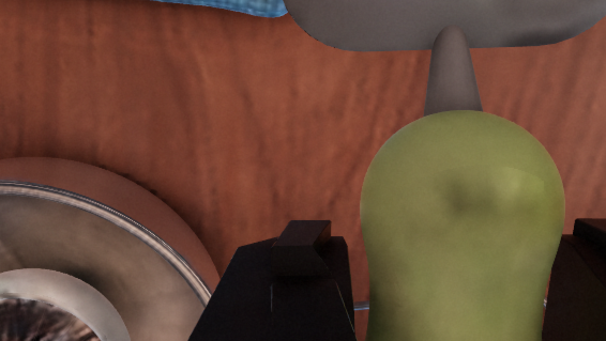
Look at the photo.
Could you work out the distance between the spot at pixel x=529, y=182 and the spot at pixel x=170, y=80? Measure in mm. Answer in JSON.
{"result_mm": 125}
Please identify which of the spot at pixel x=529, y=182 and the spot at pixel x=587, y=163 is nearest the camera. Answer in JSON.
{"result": "spot at pixel x=529, y=182"}
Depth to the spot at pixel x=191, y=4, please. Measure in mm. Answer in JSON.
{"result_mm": 173}
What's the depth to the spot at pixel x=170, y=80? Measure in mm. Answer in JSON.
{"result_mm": 179}
